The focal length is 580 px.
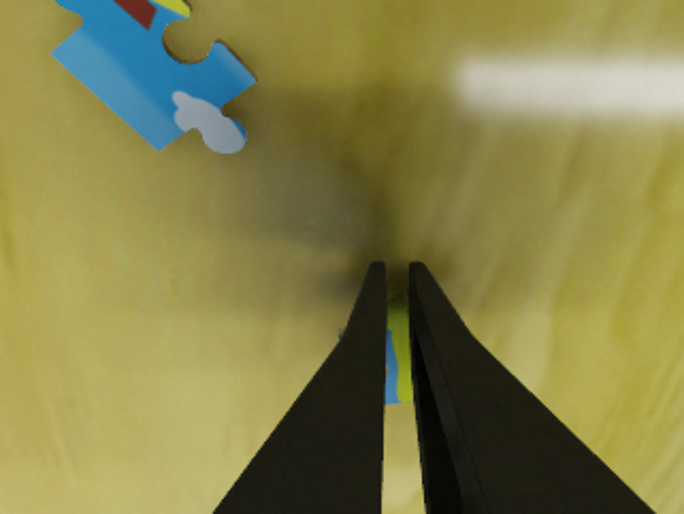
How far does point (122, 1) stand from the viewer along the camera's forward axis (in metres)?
0.105

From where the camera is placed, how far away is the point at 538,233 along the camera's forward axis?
0.146m

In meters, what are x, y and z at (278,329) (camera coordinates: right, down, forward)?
(-0.018, 0.017, 0.175)

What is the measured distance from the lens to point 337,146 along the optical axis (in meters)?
0.130

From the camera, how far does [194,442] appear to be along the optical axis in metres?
0.216

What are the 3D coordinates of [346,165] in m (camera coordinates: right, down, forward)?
(0.001, -0.023, 0.133)

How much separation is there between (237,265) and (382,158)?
5.1 cm

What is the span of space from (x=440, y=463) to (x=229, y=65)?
89 mm

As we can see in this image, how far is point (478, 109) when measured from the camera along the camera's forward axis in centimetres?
12.1

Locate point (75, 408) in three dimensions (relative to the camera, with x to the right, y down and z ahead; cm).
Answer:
(-8.4, 4.3, 20.5)

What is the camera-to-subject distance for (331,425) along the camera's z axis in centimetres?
8.6

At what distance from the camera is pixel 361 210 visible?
0.143m

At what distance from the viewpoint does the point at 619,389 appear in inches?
7.42

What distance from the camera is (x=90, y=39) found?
0.364 feet

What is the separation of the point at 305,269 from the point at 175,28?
0.071 meters
